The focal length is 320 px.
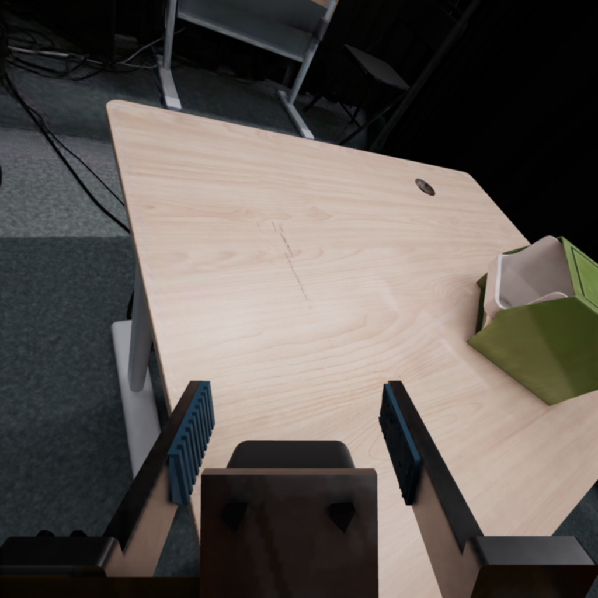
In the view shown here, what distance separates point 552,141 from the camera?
52.55 inches

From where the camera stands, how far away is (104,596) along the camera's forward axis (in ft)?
0.218

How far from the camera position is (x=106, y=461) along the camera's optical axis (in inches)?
27.28

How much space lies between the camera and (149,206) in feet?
1.070

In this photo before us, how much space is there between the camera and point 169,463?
10.6 cm

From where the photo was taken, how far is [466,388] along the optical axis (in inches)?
14.74

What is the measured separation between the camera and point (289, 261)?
367 mm

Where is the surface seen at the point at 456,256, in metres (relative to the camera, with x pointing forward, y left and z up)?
(0.546, -0.265, 0.072)

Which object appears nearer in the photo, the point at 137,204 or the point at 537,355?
the point at 137,204

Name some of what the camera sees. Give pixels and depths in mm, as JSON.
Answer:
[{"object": "green box", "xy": [546, 340], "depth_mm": 371}]

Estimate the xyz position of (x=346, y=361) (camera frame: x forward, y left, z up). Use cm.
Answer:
(32.3, -4.7, -6.2)

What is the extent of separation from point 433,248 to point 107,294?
0.836 m

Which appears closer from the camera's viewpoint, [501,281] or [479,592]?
[479,592]

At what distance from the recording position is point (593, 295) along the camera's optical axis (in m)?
0.352

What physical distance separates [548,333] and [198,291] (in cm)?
38.1

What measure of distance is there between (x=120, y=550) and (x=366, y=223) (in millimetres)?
463

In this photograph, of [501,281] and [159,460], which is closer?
[159,460]

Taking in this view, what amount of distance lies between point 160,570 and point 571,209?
1.812 metres
